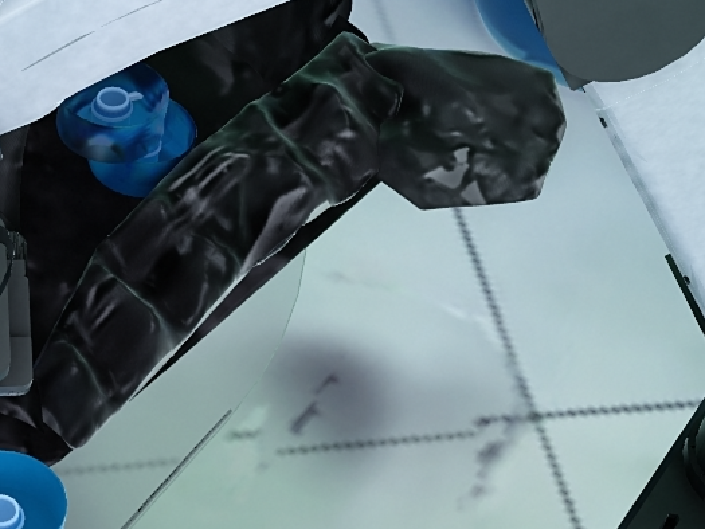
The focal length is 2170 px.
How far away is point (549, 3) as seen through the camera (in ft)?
2.294

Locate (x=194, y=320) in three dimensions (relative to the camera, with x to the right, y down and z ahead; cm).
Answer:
(-7.3, 2.6, 99.1)

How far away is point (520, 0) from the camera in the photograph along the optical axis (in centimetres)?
189.9

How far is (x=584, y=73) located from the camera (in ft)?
2.386

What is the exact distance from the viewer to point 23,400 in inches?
37.09

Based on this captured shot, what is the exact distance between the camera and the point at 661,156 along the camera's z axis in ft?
2.630

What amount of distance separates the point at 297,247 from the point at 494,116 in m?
0.119

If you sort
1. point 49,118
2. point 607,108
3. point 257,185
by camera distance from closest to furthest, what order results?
point 607,108 < point 257,185 < point 49,118

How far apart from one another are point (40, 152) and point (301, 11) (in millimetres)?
168

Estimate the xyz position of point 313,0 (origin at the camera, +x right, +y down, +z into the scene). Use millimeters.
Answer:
(-21, -143, 1175)

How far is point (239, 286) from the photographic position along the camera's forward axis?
106.7 centimetres

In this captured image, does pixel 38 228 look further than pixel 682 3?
Yes

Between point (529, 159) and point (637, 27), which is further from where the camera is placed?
point (529, 159)

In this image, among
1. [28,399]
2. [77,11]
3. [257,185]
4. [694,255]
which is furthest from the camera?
[257,185]

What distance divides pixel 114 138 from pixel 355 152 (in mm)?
120

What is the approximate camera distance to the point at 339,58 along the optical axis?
1085mm

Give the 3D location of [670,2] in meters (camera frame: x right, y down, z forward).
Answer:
(0.104, -0.086, 0.714)

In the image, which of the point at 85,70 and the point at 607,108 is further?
the point at 607,108

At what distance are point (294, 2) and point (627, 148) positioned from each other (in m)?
0.417

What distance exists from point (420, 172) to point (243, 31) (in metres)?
0.173

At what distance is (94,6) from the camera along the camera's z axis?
677mm

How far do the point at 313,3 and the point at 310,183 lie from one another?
198mm

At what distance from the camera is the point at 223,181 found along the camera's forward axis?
3.236 feet
